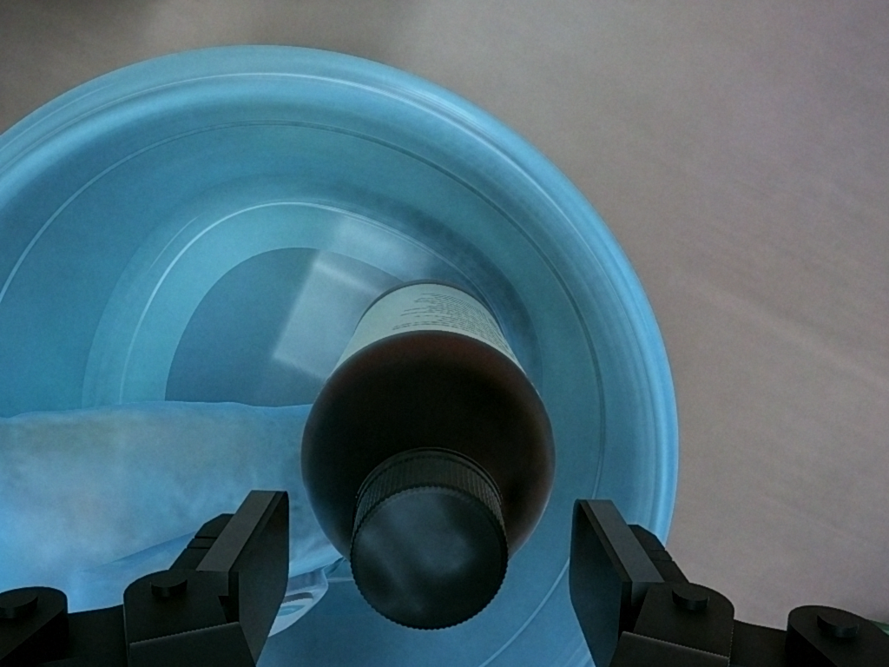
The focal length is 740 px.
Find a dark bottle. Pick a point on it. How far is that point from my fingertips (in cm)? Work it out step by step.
Where the fingertips would meet: pixel (430, 544), depth ≈ 15.0 cm
Dark bottle: pixel (445, 374), depth ≈ 17.0 cm
Ahead = object depth − fingertip depth = 17.0 − 15.0 = 2.0 cm
Right of the fingertips ≈ 0.3 cm
Down from the fingertips ≈ -3.3 cm
Total distance = √(ahead² + right² + down²) = √(2.0² + 0.3² + (-3.3)²) = 3.9 cm
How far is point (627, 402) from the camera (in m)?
0.242
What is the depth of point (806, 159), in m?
0.318
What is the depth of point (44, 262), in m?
0.261
